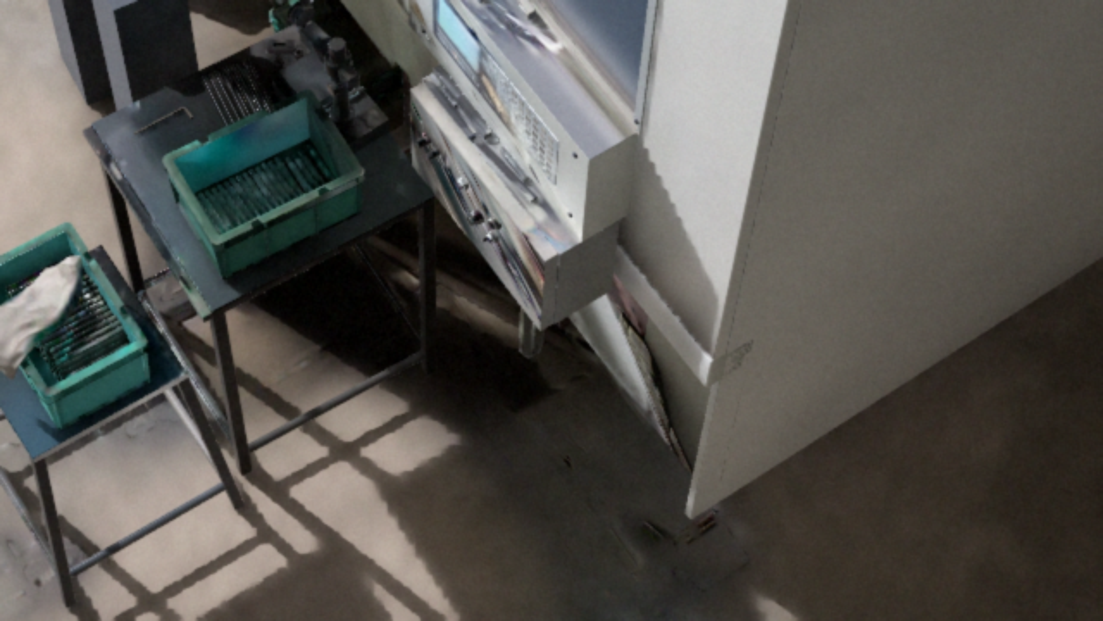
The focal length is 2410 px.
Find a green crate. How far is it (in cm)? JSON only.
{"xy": [278, 235], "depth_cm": 423.1}
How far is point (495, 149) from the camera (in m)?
4.102
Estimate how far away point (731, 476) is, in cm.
461.9
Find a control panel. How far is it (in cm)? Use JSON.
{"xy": [562, 135], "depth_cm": 384.1}
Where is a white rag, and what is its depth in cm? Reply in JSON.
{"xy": [24, 318], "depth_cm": 416.1}
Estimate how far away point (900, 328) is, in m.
4.538
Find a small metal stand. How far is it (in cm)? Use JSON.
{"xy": [31, 435], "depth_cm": 424.3}
